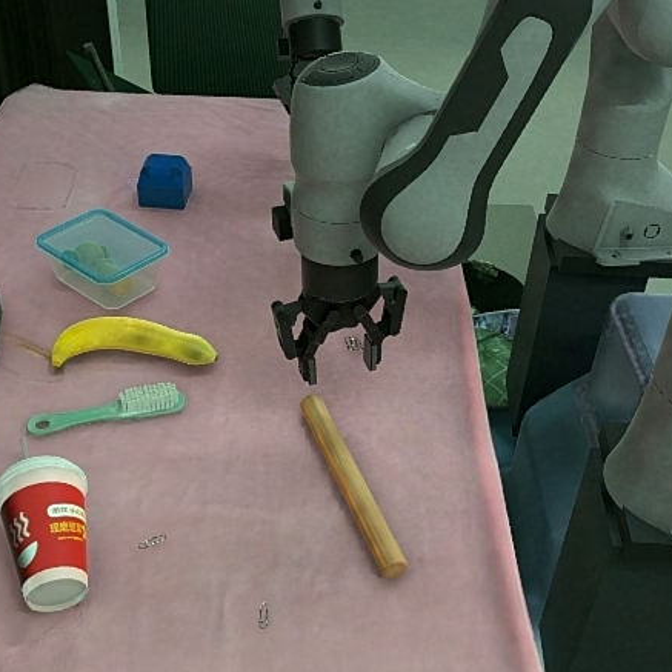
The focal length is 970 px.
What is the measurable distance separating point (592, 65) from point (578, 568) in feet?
2.083

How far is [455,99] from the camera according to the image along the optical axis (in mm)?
705

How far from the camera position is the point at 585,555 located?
1065 millimetres

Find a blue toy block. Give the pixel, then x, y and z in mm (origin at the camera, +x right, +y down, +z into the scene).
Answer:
[169, 179], at (-236, -223, 1394)

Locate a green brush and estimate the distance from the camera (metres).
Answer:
(116, 411), 1.073 metres

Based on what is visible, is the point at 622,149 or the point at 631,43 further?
the point at 622,149

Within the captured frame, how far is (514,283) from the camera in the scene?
207.9 cm

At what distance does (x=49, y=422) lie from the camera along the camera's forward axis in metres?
1.056

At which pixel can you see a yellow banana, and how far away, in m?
(139, 329), 1.139 m

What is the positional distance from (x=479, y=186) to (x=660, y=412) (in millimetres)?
321

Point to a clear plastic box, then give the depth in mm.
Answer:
(133, 286), 1220 mm

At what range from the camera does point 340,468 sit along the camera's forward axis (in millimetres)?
994

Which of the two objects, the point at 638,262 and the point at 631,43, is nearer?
the point at 631,43

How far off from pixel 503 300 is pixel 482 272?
76mm

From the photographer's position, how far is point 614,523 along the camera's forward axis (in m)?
0.985

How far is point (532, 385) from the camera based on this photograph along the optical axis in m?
1.490

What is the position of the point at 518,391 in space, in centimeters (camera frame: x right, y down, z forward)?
(28.9, 8.7, 153.2)

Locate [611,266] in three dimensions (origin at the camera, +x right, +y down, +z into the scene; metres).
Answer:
(0.378, -0.095, 1.333)

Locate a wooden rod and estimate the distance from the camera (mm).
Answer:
[382, 534], 925 mm

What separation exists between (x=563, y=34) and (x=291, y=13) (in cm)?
75.4

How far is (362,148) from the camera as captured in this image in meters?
0.823

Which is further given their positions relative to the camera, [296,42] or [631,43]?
[296,42]
